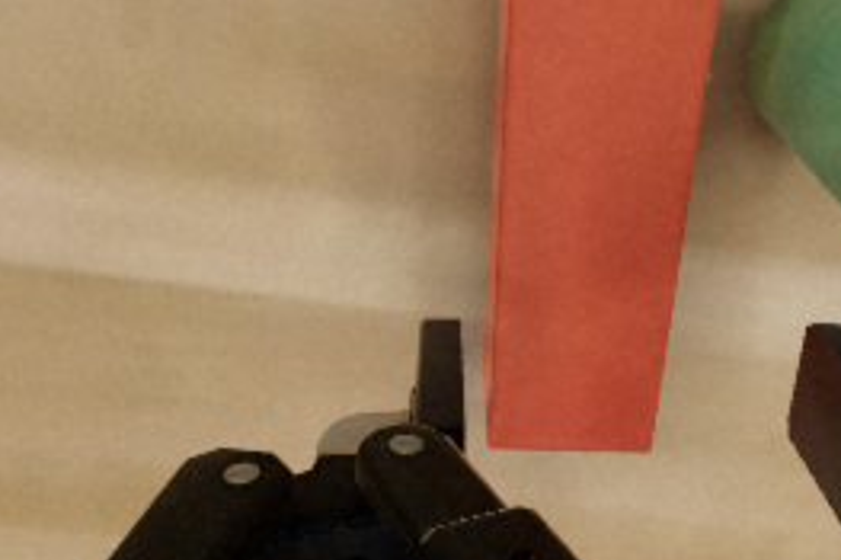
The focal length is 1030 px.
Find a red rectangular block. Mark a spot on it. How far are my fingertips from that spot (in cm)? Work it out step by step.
Where the fingertips would meet: at (625, 360), depth ≈ 17.1 cm
Red rectangular block: at (573, 270), depth ≈ 20.1 cm
Forward = object depth - fingertip depth = 20.1 - 17.1 = 3.0 cm
Right of the fingertips ≈ -0.6 cm
Down from the fingertips ≈ -1.9 cm
Straight-line distance = √(forward² + right² + down²) = √(3.0² + (-0.6)² + (-1.9)²) = 3.6 cm
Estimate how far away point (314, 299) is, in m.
0.244
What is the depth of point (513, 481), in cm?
27.4
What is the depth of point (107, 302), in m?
0.243
